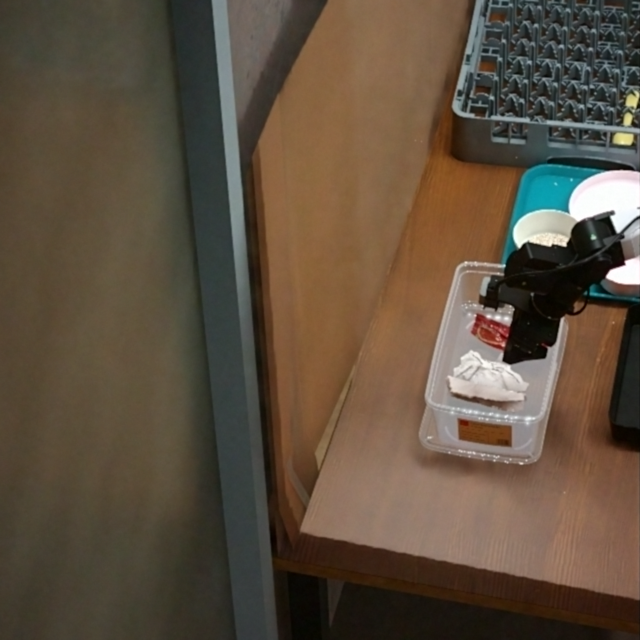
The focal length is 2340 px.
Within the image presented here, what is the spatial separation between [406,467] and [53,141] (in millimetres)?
1397

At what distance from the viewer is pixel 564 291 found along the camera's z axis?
3.479m

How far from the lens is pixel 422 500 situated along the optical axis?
3.573 meters

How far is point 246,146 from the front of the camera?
3.132 m

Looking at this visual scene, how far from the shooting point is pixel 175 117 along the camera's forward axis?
2770 mm

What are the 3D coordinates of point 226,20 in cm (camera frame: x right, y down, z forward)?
(-10.9, -34.9, 273.4)

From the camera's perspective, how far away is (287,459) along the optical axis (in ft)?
11.338

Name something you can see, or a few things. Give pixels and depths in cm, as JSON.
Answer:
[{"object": "white bowl", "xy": [557, 222], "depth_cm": 393.9}, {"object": "crumpled white napkin", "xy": [463, 390], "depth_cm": 367.7}, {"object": "grey dishwasher rack", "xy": [540, 137], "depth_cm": 403.1}, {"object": "red food wrapper", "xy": [498, 334], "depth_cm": 377.5}]

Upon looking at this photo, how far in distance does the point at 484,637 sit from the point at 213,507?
3.865 feet

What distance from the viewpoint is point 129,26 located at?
253.5cm

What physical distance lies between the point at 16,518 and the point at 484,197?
1776mm

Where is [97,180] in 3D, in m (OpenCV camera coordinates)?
(-0.238, -0.149, 2.508)

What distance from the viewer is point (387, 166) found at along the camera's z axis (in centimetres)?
376.9

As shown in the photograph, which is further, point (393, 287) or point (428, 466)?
point (393, 287)

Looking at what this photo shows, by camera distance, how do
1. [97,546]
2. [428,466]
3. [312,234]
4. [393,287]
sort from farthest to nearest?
[393,287], [428,466], [312,234], [97,546]

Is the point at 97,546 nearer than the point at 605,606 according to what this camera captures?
Yes

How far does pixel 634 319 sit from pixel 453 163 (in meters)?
0.489

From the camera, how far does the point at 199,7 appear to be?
2.670 m
